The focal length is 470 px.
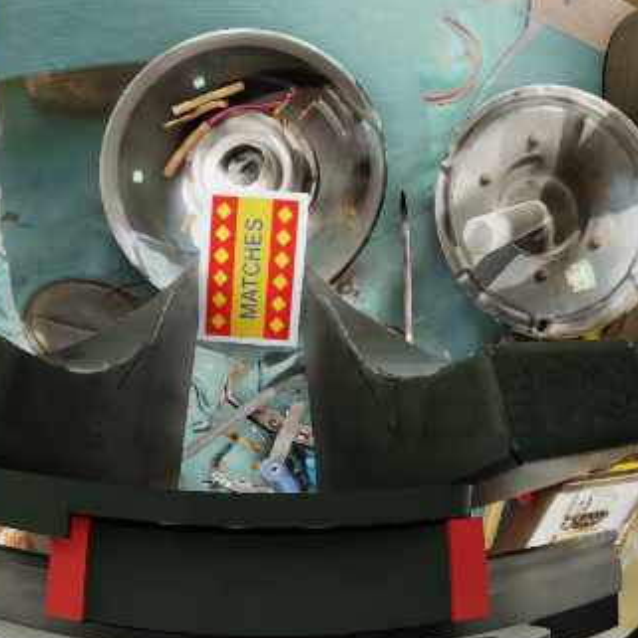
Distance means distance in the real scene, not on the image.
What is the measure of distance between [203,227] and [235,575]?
124 mm

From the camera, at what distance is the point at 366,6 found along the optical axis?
0.207 m

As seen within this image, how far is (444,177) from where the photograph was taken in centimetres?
23.3

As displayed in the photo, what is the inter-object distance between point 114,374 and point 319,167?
0.188 metres

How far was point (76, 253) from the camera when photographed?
225 mm

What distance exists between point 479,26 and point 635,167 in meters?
0.121

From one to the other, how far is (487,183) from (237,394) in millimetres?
180

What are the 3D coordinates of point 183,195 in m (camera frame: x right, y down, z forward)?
(-0.067, -0.061, 0.223)

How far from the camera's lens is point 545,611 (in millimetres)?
33

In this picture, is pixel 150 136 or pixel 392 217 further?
pixel 392 217

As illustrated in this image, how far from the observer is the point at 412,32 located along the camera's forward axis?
0.216 m

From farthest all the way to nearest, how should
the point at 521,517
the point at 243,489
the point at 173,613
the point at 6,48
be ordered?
1. the point at 521,517
2. the point at 243,489
3. the point at 6,48
4. the point at 173,613

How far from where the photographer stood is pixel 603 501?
1.011 feet

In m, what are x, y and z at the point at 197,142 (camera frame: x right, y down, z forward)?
(-0.058, -0.086, 0.212)

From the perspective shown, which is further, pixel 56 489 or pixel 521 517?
pixel 521 517

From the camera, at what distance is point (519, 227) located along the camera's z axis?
160 millimetres

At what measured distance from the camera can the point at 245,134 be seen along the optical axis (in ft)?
0.683
